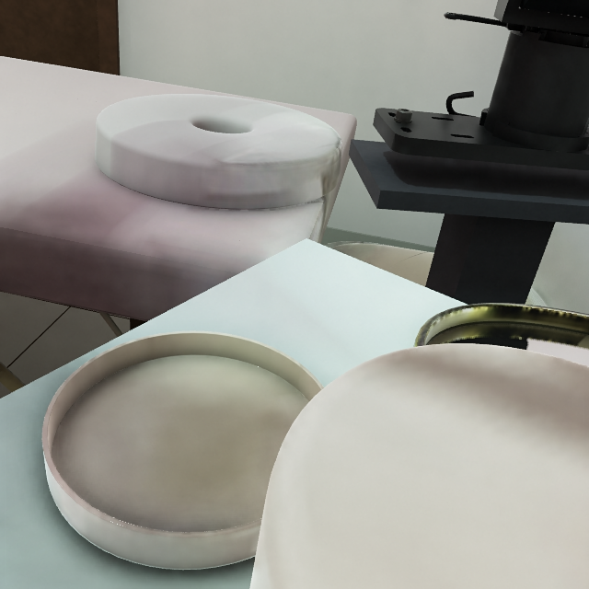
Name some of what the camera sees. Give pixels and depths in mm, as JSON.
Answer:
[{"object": "round cushion", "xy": [130, 144], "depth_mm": 634}]

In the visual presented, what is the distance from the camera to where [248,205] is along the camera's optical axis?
641 mm

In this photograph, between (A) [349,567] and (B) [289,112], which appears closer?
(A) [349,567]

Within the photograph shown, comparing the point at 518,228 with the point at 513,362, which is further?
the point at 518,228

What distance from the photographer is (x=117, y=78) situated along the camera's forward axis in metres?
1.09

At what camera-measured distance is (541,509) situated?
0.07 meters

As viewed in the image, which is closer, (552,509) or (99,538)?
(552,509)

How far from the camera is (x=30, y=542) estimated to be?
153mm

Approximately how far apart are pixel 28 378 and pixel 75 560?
4.757 ft

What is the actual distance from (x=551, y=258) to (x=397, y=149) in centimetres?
58.3

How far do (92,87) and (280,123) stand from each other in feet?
1.43

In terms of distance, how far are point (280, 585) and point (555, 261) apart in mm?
863

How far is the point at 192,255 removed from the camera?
545 millimetres

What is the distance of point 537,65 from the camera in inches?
13.51

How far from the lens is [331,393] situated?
0.09 m

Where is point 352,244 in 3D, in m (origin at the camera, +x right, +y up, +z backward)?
(0.088, 0.076, -0.901)

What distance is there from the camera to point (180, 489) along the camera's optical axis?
168mm

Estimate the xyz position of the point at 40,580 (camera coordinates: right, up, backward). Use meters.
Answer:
(-0.062, -0.070, -0.145)
